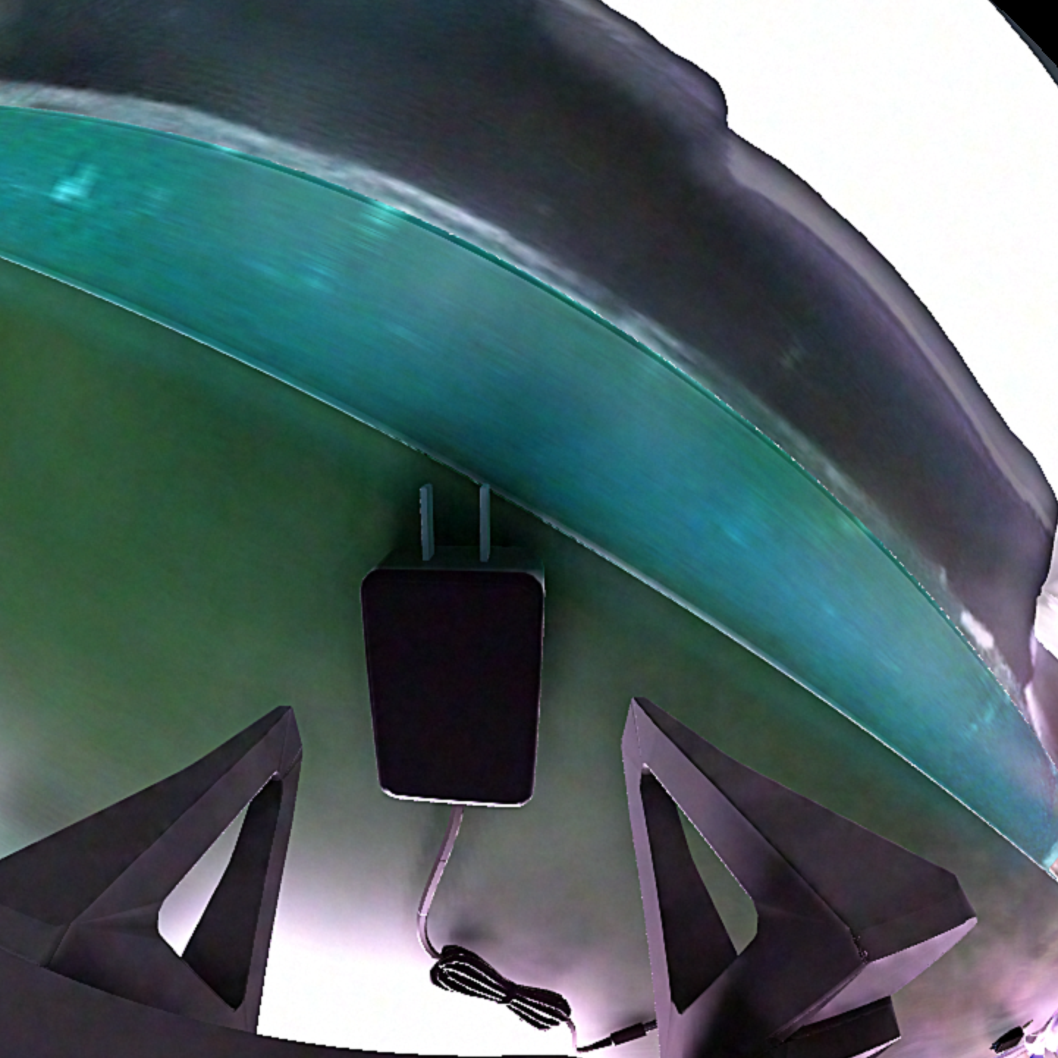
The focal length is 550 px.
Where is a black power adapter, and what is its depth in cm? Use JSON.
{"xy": [451, 709], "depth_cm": 12.0}
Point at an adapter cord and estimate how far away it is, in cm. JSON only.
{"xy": [524, 1002], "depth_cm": 17.7}
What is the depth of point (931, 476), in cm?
11.6
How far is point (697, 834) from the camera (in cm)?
16.6
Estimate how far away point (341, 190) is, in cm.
9.8
